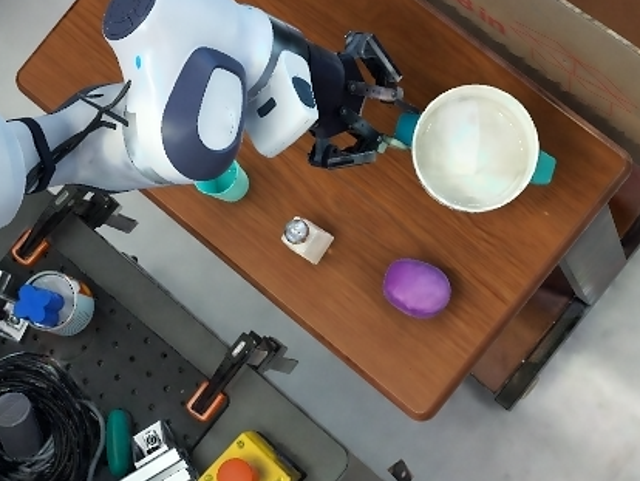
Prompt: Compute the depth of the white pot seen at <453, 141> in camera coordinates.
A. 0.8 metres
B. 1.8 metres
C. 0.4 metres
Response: B. 1.8 metres

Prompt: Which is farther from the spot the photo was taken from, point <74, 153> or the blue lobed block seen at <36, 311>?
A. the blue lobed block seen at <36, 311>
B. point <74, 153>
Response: A. the blue lobed block seen at <36, 311>

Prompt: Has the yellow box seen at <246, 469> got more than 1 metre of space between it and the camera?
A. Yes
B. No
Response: A. Yes

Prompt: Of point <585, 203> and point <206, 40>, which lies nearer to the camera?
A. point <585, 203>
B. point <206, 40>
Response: B. point <206, 40>

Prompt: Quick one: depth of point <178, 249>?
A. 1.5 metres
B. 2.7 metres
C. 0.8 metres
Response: B. 2.7 metres

